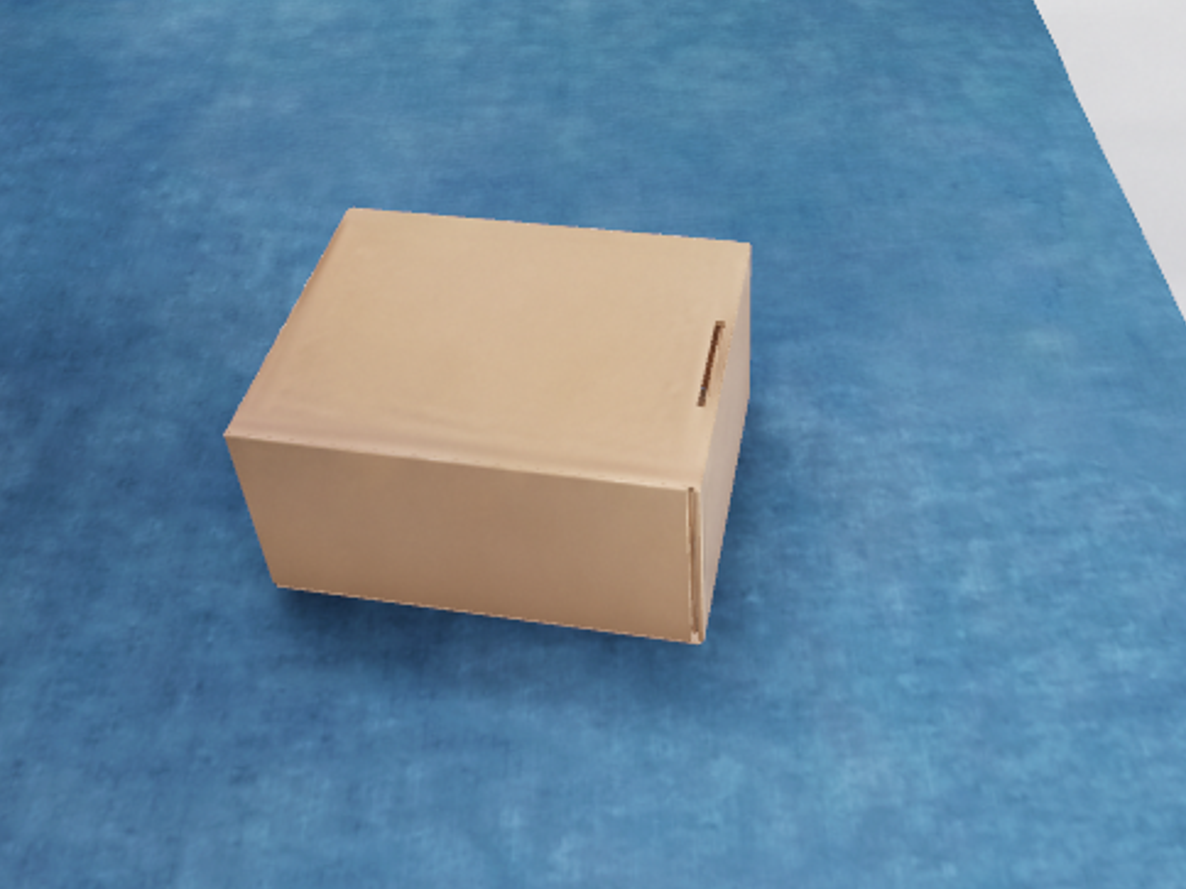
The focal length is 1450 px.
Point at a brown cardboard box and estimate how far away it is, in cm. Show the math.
Location: (434, 368)
Edge pixels: (254, 379), (739, 446)
Size in the image = √((739 - 254)² + (446 - 379)²) = 490 px
Actual size ≈ 12.1 cm
Distance = focal length × actual size / size in the image = 1450 × 12.1 / 490 = 35.8 cm
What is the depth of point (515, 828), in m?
0.326
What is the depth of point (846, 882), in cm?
31.3
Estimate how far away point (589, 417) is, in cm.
34.1
